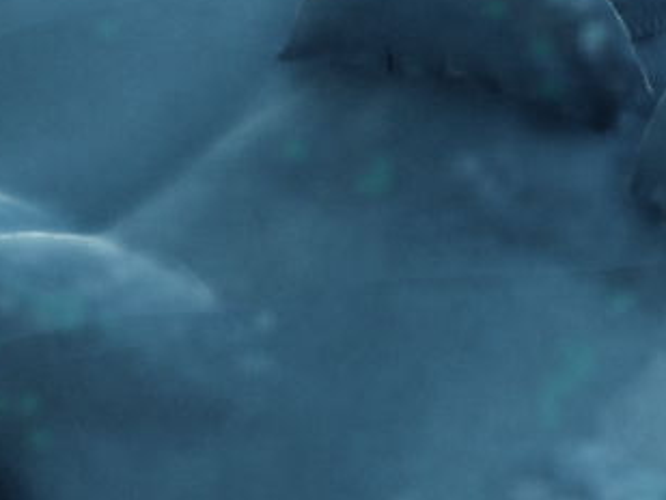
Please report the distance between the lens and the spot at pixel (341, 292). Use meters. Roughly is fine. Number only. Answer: 0.37
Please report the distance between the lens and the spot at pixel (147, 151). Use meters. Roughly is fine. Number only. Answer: 0.40
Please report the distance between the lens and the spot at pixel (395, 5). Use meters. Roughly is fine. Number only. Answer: 0.39
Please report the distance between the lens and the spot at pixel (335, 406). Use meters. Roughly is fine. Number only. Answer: 0.37
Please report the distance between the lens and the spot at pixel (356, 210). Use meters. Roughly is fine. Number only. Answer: 0.38
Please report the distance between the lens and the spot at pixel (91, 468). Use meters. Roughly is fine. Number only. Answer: 0.37
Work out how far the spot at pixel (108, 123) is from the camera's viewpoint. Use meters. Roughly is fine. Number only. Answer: 0.41
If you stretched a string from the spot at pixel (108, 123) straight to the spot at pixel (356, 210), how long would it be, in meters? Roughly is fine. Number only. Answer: 0.04
